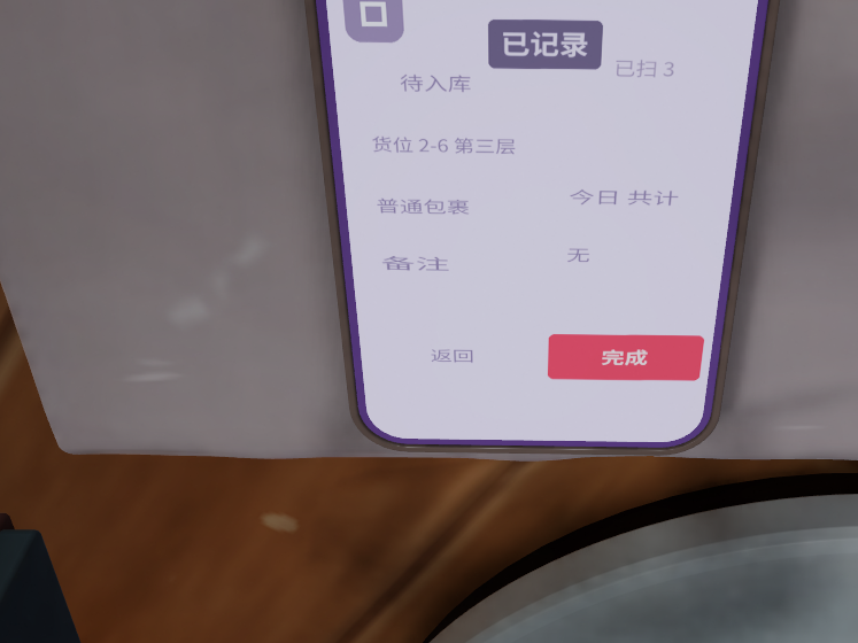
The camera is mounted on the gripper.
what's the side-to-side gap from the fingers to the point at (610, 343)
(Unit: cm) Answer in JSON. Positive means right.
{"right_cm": 1.8}
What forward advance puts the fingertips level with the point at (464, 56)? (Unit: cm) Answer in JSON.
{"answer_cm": 9.2}
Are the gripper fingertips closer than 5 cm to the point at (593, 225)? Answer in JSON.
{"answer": false}
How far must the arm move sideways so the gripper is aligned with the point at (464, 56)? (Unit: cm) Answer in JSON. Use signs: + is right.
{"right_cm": -0.9}
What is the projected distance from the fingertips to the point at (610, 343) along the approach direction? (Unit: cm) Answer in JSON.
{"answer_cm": 9.2}
